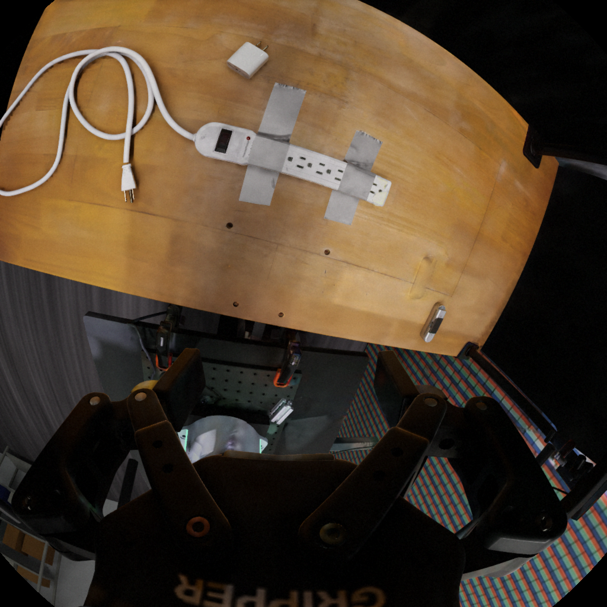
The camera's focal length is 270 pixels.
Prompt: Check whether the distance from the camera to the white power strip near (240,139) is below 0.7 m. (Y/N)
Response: Y

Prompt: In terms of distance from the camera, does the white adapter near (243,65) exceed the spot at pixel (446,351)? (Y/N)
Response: N

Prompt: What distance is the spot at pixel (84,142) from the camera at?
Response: 0.269 m or so.

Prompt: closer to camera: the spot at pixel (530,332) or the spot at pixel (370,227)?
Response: That's the spot at pixel (370,227).

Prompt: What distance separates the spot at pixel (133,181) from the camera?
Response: Maybe 0.305 m.

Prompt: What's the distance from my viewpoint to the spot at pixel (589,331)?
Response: Estimated at 0.350 m.

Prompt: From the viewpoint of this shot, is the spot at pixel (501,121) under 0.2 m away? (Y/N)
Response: N

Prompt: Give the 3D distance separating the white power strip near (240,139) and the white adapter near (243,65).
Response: It comes to 0.112 m.

